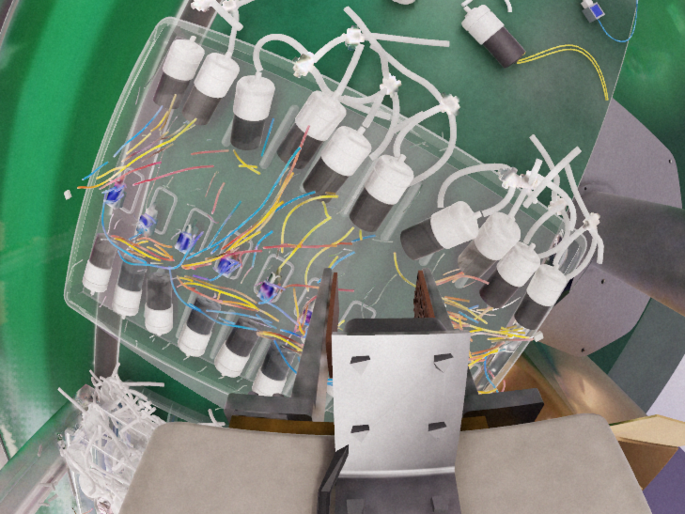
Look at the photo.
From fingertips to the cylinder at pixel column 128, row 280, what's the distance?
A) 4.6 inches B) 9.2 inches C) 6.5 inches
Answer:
B
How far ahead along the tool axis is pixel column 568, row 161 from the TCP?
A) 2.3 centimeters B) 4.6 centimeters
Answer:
B
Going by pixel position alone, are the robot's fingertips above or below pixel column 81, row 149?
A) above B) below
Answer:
B
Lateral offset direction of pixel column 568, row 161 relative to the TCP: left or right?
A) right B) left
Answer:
A
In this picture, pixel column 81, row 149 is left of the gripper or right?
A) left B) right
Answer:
A
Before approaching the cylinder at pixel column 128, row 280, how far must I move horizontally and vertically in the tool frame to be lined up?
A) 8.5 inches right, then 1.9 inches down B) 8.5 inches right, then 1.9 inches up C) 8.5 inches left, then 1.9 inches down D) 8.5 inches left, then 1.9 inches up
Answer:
C
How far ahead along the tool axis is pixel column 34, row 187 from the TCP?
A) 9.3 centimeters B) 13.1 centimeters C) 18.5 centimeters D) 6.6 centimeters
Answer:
B
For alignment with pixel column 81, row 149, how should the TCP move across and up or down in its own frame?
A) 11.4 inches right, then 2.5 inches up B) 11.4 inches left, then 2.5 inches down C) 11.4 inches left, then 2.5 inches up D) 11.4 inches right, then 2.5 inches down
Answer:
C
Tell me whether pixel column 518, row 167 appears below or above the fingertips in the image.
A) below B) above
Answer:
B
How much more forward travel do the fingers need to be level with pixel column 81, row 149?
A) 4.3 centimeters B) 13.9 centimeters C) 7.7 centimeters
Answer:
B
